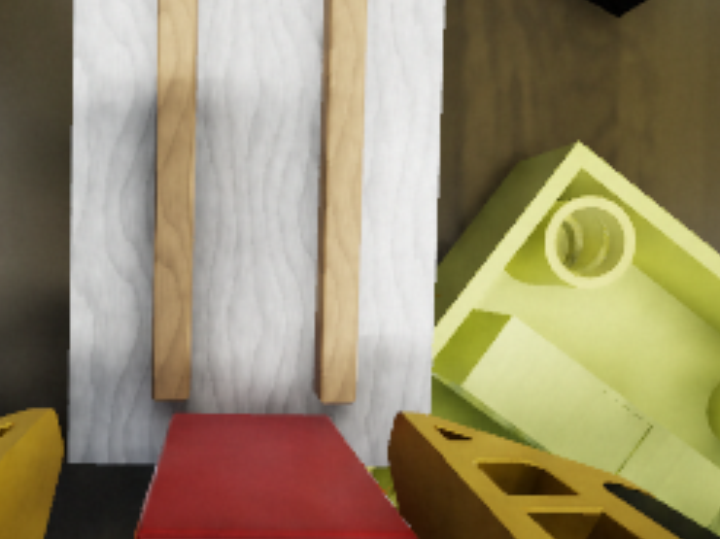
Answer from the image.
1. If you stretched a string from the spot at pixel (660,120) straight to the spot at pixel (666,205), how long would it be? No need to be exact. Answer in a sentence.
In the real scene, the spot at pixel (660,120) and the spot at pixel (666,205) are separated by 4 cm, point to point.
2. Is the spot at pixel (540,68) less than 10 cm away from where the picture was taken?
No.
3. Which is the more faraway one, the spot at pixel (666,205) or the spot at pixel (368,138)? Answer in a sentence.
Of the spot at pixel (666,205) and the spot at pixel (368,138), the more remote from the camera is the spot at pixel (666,205).
